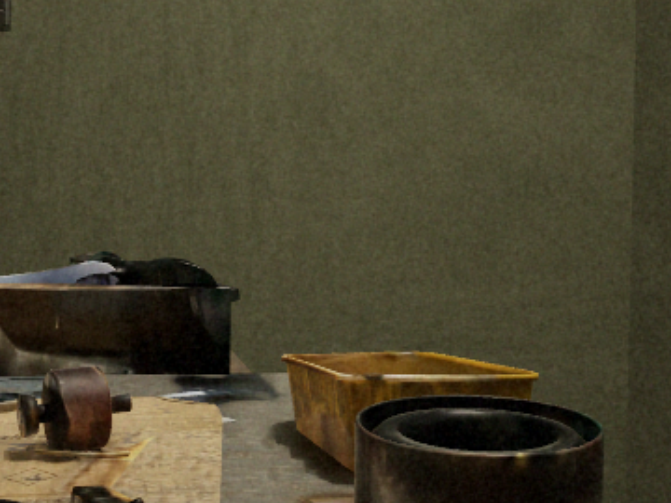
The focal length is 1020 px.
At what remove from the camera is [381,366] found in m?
0.921

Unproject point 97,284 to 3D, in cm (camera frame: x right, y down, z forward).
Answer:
(-26.1, 3.6, 111.9)

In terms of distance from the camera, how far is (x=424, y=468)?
17.80 inches

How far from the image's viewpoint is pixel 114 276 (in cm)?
111.5

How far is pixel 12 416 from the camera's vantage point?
0.885m

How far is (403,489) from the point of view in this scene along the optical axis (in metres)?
0.459

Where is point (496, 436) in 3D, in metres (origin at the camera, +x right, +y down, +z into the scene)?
(0.084, 0.097, 0.537)

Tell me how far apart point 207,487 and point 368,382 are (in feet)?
0.428

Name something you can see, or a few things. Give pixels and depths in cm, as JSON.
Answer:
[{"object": "reddish-brown cylinder", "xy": [64, 414], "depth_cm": 74.4}, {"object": "white sheet", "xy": [92, 267], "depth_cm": 110.4}]

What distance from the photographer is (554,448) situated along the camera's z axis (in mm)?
472

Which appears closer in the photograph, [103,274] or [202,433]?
[202,433]

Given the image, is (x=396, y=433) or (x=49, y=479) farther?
(x=49, y=479)

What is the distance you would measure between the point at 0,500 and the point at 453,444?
292 mm

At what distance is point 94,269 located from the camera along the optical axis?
110.6cm

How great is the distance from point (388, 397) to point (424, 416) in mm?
183

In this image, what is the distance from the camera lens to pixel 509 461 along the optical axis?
443mm

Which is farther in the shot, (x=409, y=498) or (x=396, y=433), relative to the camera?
(x=396, y=433)

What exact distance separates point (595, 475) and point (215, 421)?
463mm
